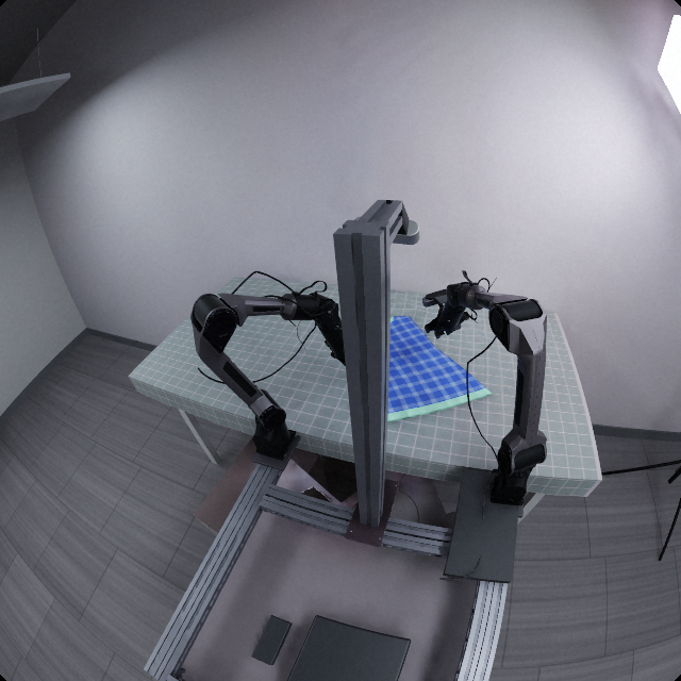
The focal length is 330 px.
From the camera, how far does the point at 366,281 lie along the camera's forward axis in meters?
0.28

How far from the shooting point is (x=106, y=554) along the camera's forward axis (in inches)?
44.46

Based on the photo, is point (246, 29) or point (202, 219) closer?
point (246, 29)

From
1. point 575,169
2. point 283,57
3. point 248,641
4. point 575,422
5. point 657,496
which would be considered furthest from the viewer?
point 657,496

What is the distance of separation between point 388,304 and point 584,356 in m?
1.45

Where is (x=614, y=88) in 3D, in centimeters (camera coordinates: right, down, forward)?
(92.8, -85.3, 59.2)

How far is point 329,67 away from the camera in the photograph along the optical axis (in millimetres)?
907

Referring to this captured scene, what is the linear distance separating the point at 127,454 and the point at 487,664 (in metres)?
2.06

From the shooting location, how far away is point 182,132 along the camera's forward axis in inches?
48.19

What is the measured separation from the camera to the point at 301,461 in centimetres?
113.8

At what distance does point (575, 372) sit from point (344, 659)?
1065 mm

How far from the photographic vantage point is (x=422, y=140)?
0.99m

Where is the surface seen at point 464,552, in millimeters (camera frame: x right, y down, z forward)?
(254, 434, 542)

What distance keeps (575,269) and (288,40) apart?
4.674ft

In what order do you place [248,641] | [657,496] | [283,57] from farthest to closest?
[657,496]
[283,57]
[248,641]

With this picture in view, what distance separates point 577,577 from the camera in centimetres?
91.0

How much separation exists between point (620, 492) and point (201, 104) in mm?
2811

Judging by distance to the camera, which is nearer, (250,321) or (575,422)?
(575,422)

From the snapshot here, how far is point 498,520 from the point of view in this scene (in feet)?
1.92

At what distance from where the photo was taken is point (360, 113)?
996 millimetres

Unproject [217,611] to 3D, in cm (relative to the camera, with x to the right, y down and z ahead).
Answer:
(-29.5, 65.0, 56.1)

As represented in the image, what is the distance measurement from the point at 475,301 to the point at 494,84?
0.80 m

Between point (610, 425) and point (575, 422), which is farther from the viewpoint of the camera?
point (610, 425)
